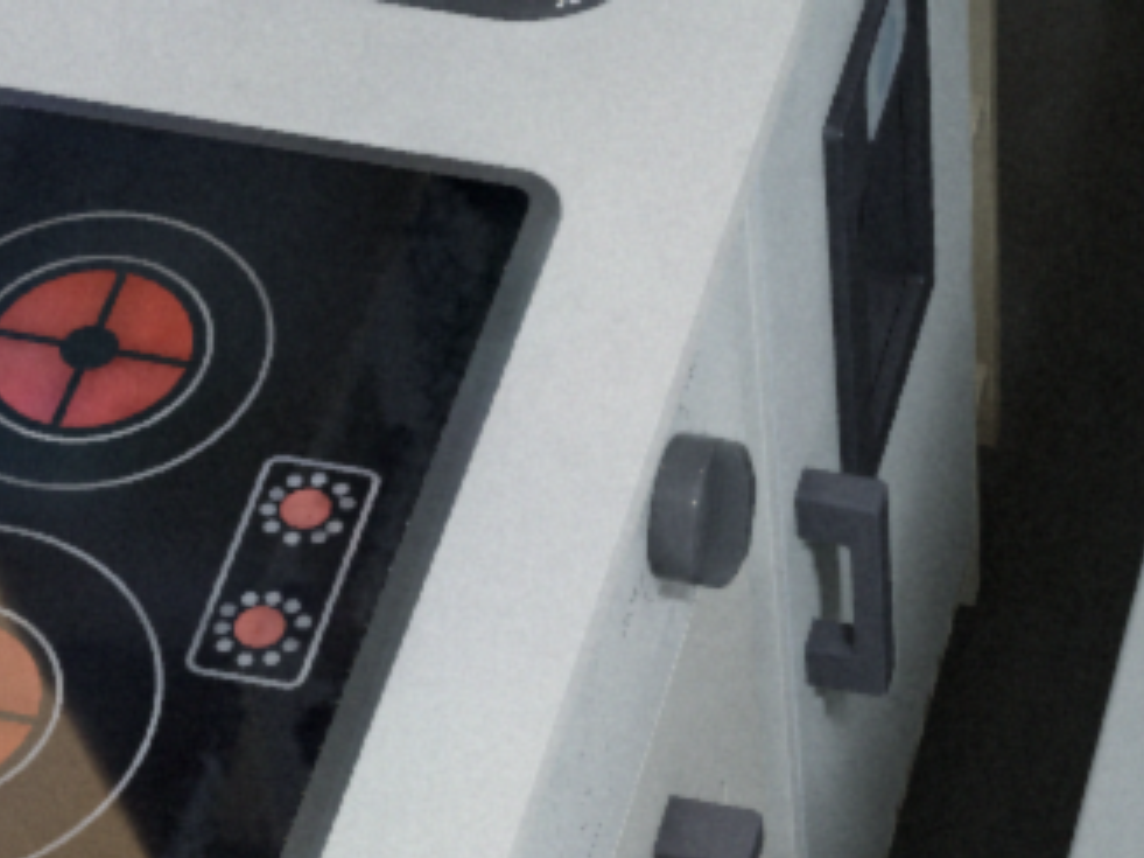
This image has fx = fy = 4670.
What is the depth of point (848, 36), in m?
1.349
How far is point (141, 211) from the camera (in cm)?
118.0
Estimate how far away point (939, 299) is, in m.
1.589
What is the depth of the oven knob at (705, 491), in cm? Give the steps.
True size ≈ 3.8 cm
Edges: (690, 584), (715, 438)
Apparent size = √((715 − 690)² + (584 − 438)²) = 148 px
Distance = focal length × true size / apparent size = 4670 × 3.8 / 148 = 119.9 cm
